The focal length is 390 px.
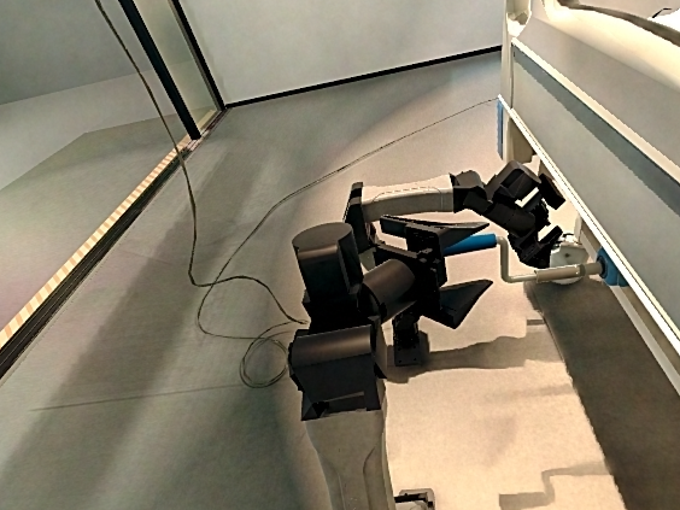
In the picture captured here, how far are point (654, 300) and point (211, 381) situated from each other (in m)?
1.082

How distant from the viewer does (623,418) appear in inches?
28.95

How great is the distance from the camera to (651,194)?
326 mm

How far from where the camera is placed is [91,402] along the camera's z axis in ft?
3.939

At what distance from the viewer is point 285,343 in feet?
3.857

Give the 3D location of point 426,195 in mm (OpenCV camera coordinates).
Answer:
(172, -113, 759)

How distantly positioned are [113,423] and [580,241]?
133.9 cm

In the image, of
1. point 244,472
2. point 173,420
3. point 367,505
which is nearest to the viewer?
point 367,505

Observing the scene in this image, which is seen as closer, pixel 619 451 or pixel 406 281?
pixel 406 281

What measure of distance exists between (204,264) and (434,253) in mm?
1396

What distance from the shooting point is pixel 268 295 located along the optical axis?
1.374m

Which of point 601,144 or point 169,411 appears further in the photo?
point 169,411

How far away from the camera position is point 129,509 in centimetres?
89.8

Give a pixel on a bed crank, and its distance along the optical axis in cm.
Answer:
(462,248), 51.0 cm

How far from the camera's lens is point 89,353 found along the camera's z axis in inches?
54.37

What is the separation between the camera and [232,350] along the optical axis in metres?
1.212

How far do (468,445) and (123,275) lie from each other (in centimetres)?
153.9

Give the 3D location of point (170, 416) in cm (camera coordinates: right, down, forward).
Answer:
(-44.9, 43.8, 107.6)
